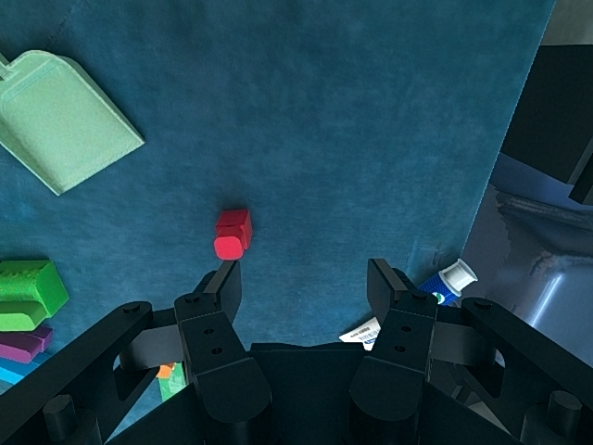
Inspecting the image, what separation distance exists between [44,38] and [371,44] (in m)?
0.30

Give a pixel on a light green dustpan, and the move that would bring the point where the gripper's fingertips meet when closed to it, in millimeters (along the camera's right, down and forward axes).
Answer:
(79, 138), offset (-231, -115, 176)

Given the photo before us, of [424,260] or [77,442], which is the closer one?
[77,442]

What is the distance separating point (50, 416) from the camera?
6.4 centimetres

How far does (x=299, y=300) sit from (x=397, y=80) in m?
0.29

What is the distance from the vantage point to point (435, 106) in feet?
1.03

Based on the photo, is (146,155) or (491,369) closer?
(491,369)

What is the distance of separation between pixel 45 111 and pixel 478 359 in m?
0.41

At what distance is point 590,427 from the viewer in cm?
6.3

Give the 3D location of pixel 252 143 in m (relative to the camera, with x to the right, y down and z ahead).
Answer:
(-0.046, -0.084, 0.333)

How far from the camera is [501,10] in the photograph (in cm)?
27.8

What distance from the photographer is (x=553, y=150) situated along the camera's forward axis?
1.241 feet

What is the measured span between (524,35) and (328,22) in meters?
0.18

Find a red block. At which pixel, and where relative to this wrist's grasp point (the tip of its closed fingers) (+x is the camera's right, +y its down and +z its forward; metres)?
(229, 235), offset (-0.072, -0.014, 0.167)

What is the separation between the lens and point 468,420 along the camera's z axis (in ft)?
0.20

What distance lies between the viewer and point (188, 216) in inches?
14.74

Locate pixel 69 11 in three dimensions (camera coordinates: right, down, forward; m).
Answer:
(-0.201, -0.186, 0.278)

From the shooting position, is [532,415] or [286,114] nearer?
[532,415]

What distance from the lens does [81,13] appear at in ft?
0.92
